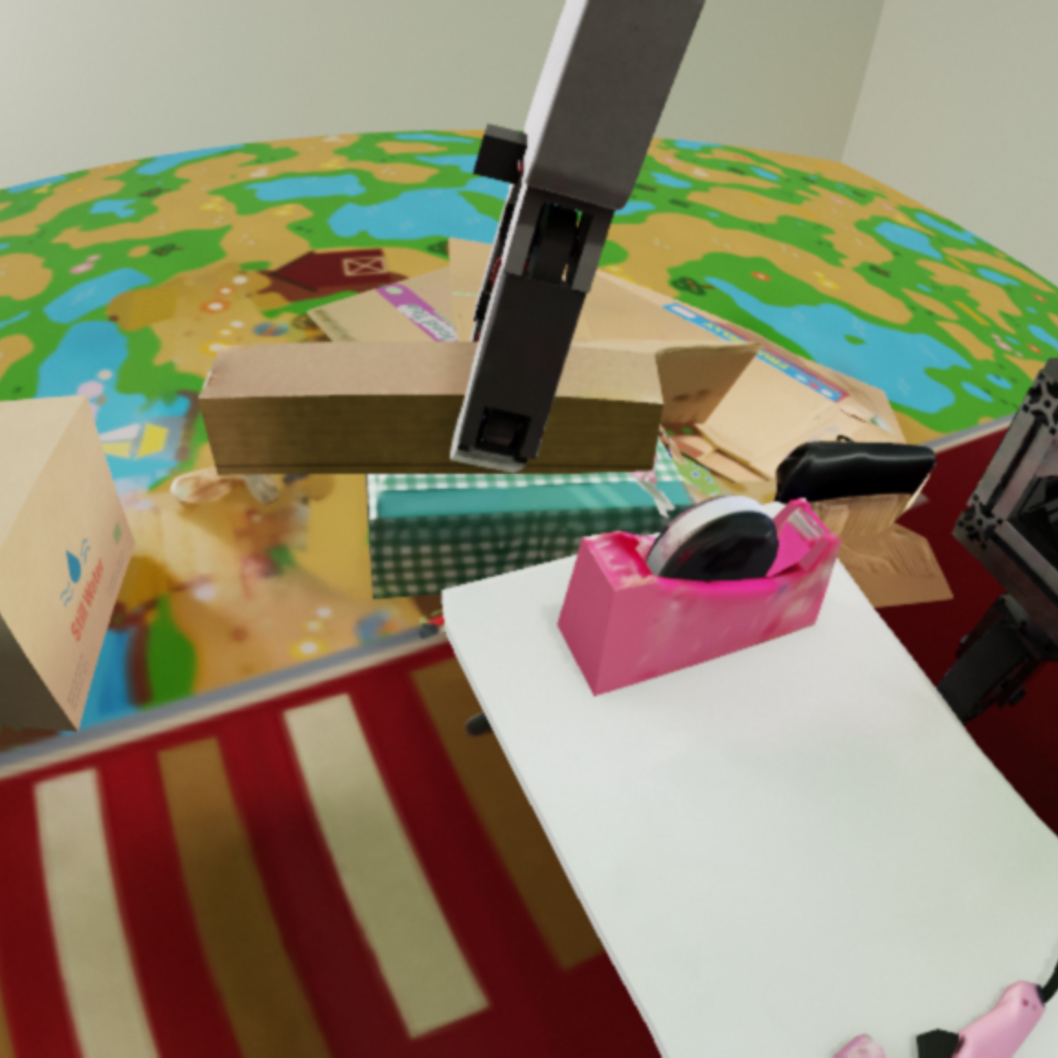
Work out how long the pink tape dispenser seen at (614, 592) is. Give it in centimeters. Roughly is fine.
19 centimeters

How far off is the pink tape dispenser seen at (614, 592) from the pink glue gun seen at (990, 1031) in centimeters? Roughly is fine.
32 centimeters

